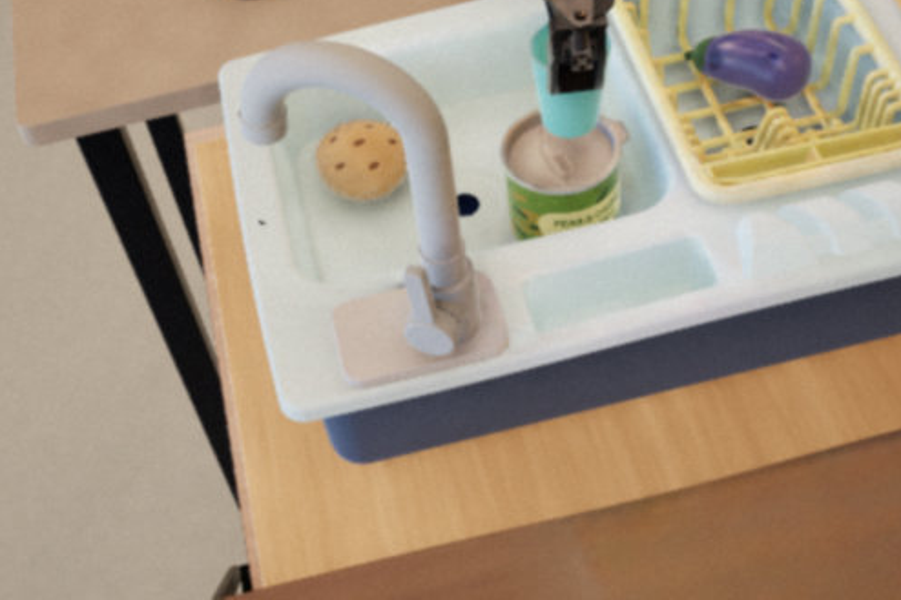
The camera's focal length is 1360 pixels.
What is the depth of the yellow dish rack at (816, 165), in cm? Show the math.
True size ≈ 13.3 cm
Edge pixels: (649, 96), (886, 43)
Apparent size = √((886 - 649)² + (96 - 43)²) = 243 px
Distance = focal length × true size / apparent size = 1360 × 13.3 / 243 = 74.4 cm
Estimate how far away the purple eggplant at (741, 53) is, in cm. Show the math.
True size ≈ 6.6 cm
Edge pixels: (704, 39), (809, 80)
Apparent size = √((809 - 704)² + (80 - 39)²) = 113 px
Distance = focal length × true size / apparent size = 1360 × 6.6 / 113 = 79.4 cm
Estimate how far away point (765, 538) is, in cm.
57.2
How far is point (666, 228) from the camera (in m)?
0.699
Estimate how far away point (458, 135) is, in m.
0.842
